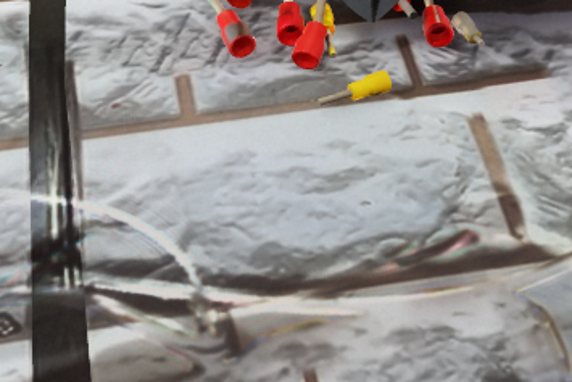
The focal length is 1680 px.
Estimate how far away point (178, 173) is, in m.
0.570
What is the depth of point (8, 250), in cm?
53.8
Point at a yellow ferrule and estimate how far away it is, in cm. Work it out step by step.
Position in the image: (382, 83)
Endpoints: (317, 103), (389, 79)
Size in pixels = sqrt((389 - 317)^2 + (103 - 79)^2) = 76 px
Real size: about 2.8 cm
Distance from the camera = focal length * real size / size in pixels = 1680 * 2.8 / 76 = 61.9 cm
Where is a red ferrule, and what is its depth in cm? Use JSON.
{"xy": [435, 20], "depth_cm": 62.7}
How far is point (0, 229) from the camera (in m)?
0.545
